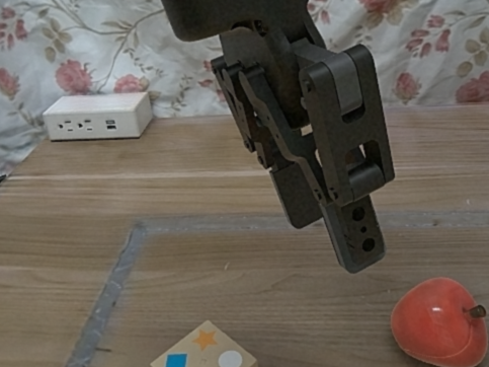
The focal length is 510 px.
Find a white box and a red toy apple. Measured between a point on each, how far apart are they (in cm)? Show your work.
White box: pixel (127, 121), depth ≈ 71.6 cm
Red toy apple: pixel (461, 337), depth ≈ 31.9 cm
Difference in the image plane ≈ 32.2 cm
Depth difference = 71.6 − 31.9 = 39.7 cm
Distance = √(difference in the image plane² + depth difference²) = √(32.2² + 39.7²) = 51.1 cm
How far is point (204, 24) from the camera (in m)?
0.205
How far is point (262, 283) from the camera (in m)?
0.441
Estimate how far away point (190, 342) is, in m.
0.332
